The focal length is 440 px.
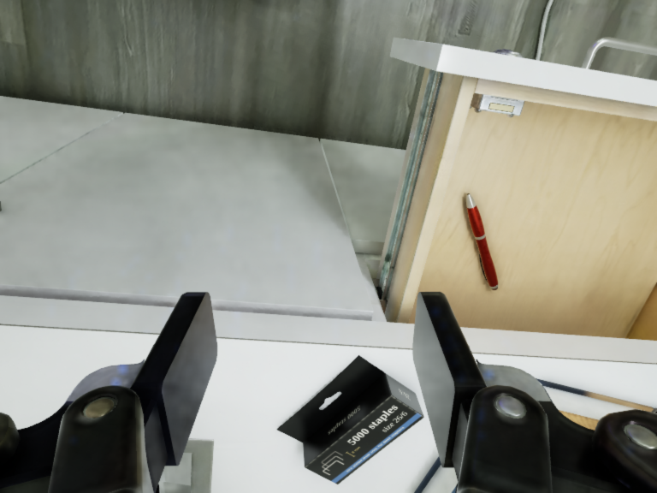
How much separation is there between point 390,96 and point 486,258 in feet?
2.396

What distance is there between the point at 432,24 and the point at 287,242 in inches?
31.99

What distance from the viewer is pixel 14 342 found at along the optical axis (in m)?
0.338

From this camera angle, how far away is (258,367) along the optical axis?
1.222 feet

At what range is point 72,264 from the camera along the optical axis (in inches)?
16.28

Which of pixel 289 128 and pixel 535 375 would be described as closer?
pixel 535 375

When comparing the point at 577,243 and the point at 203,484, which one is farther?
the point at 577,243

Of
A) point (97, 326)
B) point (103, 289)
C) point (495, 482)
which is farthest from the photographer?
point (103, 289)

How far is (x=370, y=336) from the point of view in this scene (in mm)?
387

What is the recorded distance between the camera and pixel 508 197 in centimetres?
49.7

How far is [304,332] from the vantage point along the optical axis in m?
0.378

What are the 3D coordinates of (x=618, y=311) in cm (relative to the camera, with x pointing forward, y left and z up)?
(59.1, -39.1, -8.8)

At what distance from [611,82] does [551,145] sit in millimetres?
133

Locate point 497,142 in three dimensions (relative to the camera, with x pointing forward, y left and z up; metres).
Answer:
(0.467, -0.180, 0.111)

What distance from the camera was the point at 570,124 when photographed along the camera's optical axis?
1.528ft

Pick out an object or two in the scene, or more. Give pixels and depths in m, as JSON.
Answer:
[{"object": "black box", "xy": [364, 390], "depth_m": 0.392}, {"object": "red pen", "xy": [474, 210], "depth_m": 0.486}]

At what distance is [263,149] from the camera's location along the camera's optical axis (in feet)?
2.914
